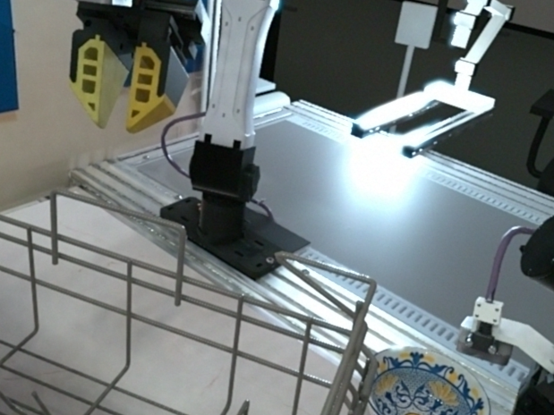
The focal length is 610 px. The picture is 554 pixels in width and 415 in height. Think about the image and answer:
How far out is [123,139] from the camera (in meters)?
1.084

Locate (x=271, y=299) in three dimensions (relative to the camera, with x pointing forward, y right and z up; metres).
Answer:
(0.780, -0.007, -0.116)

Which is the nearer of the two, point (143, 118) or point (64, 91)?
point (143, 118)

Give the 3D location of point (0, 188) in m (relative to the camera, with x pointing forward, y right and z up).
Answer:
(0.933, -0.428, 0.030)

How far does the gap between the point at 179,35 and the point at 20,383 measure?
1.274 ft

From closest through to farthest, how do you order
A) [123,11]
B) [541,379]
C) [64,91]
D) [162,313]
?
[123,11]
[541,379]
[162,313]
[64,91]

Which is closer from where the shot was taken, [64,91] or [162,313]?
[162,313]

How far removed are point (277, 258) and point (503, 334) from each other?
20.4cm

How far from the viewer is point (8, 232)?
836 millimetres

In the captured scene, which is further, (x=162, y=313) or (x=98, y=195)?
(x=98, y=195)

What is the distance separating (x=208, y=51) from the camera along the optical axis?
3.776 ft

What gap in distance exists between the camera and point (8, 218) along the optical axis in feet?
1.897

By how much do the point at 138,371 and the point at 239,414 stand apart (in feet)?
0.580

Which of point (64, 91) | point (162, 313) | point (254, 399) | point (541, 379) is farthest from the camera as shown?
point (64, 91)

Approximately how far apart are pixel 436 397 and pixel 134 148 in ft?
2.309

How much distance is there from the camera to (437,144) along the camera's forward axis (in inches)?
50.27

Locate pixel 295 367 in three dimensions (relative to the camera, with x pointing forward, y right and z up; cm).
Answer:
(68.2, 2.0, -17.5)

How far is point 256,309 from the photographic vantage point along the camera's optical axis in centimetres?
76.8

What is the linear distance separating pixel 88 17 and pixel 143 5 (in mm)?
42

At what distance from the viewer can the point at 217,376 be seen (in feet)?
2.149

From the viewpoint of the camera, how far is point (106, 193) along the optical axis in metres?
0.961

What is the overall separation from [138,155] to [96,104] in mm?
667

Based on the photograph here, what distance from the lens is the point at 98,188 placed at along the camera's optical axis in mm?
973
